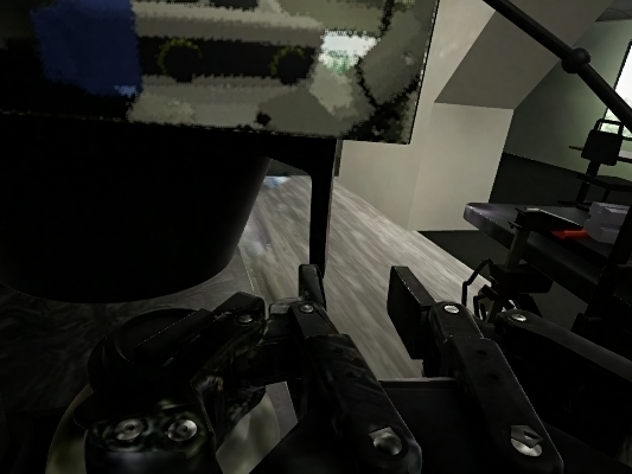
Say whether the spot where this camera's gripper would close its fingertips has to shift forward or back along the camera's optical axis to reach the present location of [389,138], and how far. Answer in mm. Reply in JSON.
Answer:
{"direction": "back", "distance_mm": 44}

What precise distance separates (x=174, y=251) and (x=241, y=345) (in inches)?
3.01

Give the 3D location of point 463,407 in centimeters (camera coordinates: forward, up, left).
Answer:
(9.1, -3.7, -3.2)

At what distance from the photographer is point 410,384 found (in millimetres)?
99

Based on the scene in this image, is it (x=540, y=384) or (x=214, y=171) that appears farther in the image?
(x=214, y=171)

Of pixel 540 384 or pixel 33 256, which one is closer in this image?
pixel 540 384

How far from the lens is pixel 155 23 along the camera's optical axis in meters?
0.10

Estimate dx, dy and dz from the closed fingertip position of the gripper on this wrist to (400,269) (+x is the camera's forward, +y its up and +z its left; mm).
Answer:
(-8, 7, -19)

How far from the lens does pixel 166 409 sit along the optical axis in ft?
0.27

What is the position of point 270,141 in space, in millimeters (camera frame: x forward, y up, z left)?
(133, 31, 15)

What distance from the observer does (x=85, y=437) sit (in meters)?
0.07

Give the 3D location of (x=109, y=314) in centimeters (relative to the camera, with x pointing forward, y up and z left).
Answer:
(58.5, -11.5, 30.7)

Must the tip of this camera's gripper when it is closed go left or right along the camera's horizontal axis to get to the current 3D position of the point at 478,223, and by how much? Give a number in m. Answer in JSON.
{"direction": "right", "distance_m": 0.241}

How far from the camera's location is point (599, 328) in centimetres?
43.6

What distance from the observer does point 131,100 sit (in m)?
0.10

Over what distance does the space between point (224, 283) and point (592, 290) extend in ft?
1.73

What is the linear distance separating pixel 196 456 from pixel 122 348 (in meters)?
0.20

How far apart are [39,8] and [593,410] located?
17.1 centimetres

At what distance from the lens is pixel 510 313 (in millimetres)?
128

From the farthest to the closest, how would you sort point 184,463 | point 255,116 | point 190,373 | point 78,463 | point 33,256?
point 78,463 > point 33,256 > point 255,116 > point 190,373 > point 184,463

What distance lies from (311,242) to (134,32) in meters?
0.12

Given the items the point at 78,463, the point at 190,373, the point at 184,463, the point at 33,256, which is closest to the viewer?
the point at 184,463

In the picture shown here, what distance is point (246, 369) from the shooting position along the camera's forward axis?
0.384ft

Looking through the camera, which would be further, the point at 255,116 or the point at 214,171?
the point at 214,171

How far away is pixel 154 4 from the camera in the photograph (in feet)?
0.32

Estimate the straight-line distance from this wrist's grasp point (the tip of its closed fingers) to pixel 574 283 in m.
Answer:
0.41

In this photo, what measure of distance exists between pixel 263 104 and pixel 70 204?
0.259ft
